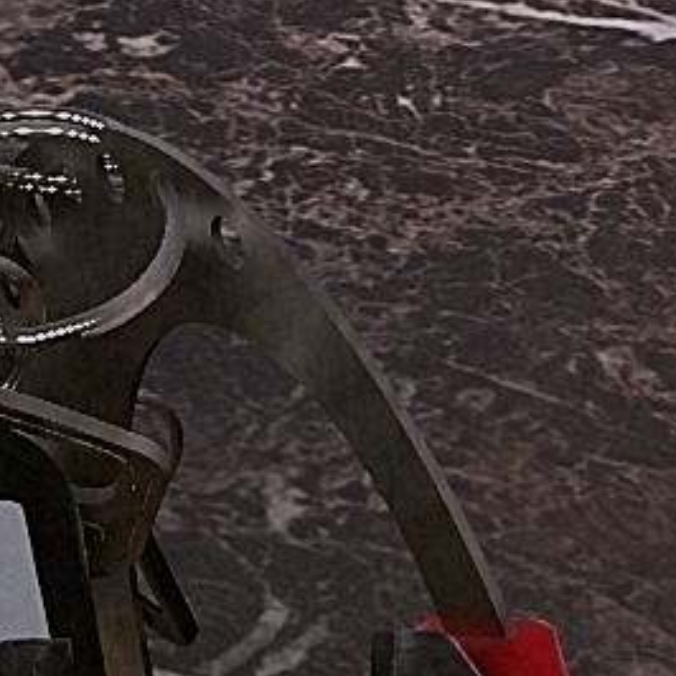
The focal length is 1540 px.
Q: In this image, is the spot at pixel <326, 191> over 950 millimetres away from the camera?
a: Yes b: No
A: b
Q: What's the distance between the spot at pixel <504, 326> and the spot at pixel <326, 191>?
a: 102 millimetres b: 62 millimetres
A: b
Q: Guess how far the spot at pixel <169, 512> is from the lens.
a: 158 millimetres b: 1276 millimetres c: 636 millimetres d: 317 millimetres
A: d
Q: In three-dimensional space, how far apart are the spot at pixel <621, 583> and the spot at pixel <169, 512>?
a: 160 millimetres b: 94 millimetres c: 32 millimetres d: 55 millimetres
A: b
